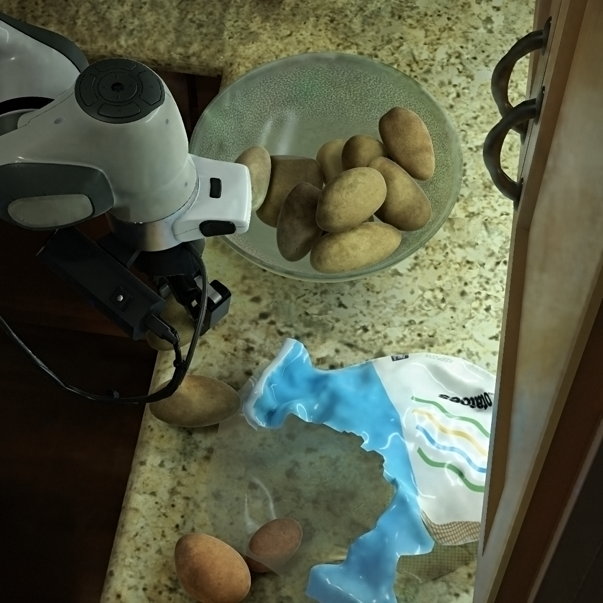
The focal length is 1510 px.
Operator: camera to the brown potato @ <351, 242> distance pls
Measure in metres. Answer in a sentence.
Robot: In camera coordinates, the brown potato @ <351, 242> has a depth of 1.56 meters.
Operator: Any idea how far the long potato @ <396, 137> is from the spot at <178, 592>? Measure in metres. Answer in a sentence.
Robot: A string stretched from the long potato @ <396, 137> to the spot at <178, 592> would measure 0.53 meters.
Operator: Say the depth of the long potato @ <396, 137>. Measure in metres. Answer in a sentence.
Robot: Seen from the camera, the long potato @ <396, 137> lies at a depth of 1.62 meters.
